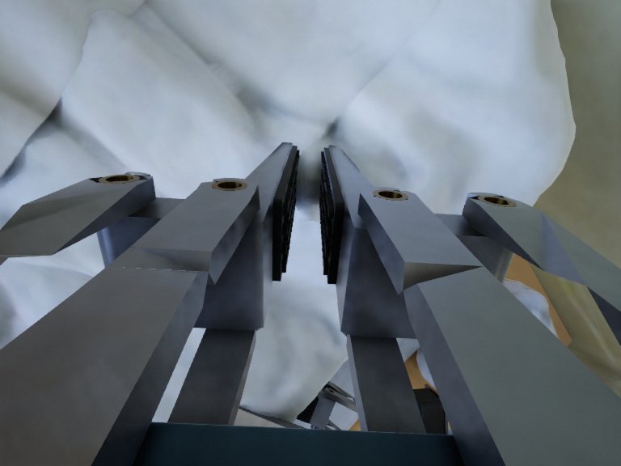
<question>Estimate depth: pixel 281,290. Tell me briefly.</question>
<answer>Pixel 281,290 sits 20.0 centimeters from the camera.</answer>
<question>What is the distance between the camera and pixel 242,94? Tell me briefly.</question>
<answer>In this image, the depth of pixel 242,94 is roughly 15.7 centimeters.</answer>
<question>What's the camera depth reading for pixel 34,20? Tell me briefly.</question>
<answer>In this image, the depth of pixel 34,20 is roughly 12.2 centimeters.</answer>
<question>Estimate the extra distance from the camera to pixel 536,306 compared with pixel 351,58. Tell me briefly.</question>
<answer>From the viewpoint, pixel 536,306 is farther than pixel 351,58 by approximately 23.0 centimeters.</answer>
